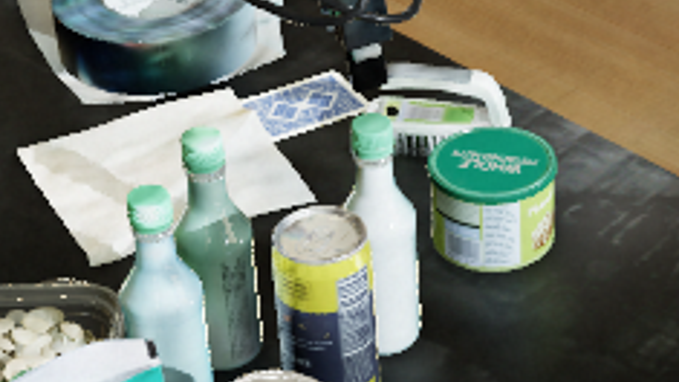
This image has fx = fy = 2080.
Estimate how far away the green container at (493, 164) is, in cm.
140.8
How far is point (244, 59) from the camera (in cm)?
161.9
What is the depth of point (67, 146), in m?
1.52
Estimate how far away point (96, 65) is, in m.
1.57
